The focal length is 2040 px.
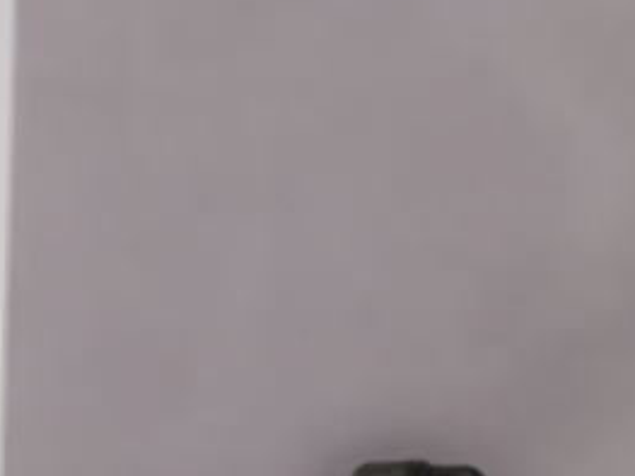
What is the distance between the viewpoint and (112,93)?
18.4 centimetres

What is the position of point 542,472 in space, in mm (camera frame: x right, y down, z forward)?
(23, 23, 203)

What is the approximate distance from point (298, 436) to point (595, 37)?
0.183 feet

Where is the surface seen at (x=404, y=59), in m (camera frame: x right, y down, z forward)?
(0.009, -0.018, 0.201)

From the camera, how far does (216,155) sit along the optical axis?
18.9 cm

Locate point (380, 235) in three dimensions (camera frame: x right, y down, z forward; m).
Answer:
(0.006, 0.000, 0.197)

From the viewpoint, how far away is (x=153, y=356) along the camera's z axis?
0.183 m

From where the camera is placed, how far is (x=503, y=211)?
205 mm

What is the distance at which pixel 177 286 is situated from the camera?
0.607ft

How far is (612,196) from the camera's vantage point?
0.212 meters

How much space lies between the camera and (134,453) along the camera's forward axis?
0.593 feet

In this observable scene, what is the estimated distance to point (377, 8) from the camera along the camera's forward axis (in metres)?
0.200

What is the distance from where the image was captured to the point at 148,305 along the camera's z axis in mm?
183
